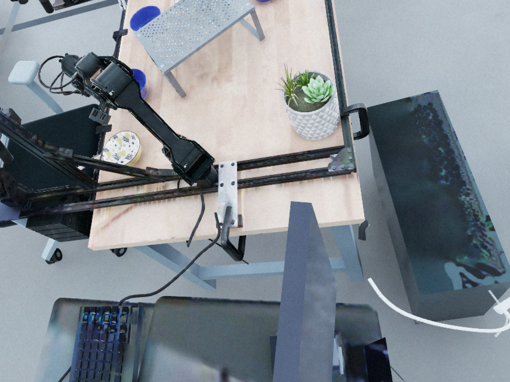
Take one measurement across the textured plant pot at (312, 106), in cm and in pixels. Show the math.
Actual size ≈ 17.6 cm
Edges: (298, 73), (329, 135)
Size in pixels = √((329 - 298)² + (135 - 73)²) = 69 px
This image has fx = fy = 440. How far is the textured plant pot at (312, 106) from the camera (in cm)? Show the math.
Depth = focal length × actual size / size in pixels = 440 × 17.6 / 69 = 112.2 cm
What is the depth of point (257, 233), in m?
1.101
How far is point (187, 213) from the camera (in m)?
1.159
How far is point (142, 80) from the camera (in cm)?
140.6
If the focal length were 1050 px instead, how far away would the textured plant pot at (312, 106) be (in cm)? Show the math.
Depth = focal length × actual size / size in pixels = 1050 × 17.6 / 69 = 267.8 cm
